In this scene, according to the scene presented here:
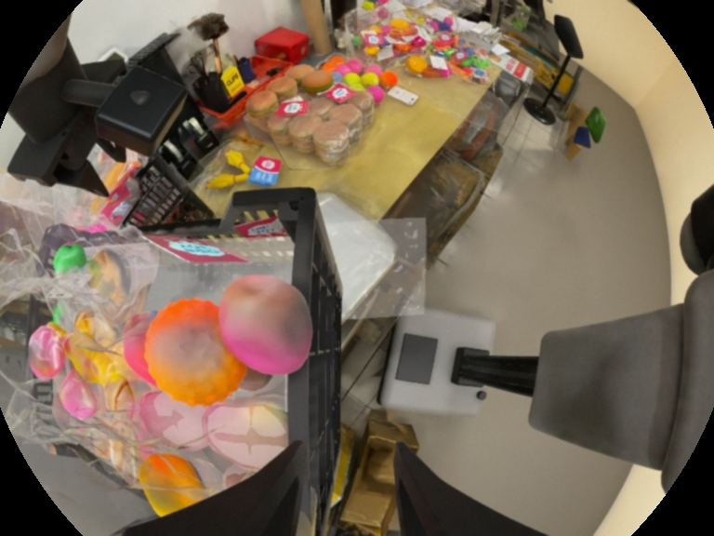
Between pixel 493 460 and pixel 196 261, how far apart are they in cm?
163.9

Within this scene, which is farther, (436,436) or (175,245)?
(436,436)

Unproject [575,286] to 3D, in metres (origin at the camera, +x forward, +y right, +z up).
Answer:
(1.323, 1.436, -0.119)

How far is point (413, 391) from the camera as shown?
1.005m

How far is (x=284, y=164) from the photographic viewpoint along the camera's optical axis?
657 mm

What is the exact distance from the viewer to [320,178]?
641mm

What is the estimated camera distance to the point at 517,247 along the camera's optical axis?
1.400 meters

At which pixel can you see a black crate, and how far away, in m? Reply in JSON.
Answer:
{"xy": [154, 160], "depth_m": 0.353}

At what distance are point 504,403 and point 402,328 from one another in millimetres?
776

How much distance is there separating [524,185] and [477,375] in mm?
1418

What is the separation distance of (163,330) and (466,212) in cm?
99.2

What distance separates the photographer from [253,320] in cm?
10.5

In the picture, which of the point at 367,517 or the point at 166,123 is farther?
the point at 367,517

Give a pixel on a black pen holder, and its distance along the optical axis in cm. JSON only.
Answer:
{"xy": [215, 102], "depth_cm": 69.8}

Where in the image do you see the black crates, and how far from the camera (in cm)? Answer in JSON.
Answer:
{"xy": [203, 207], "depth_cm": 54.1}

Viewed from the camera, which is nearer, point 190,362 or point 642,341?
point 190,362

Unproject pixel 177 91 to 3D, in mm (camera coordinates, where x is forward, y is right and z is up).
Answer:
(97, -98, 96)

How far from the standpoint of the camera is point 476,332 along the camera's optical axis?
1069mm

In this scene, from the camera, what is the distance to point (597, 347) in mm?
223

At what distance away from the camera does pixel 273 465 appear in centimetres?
6.1
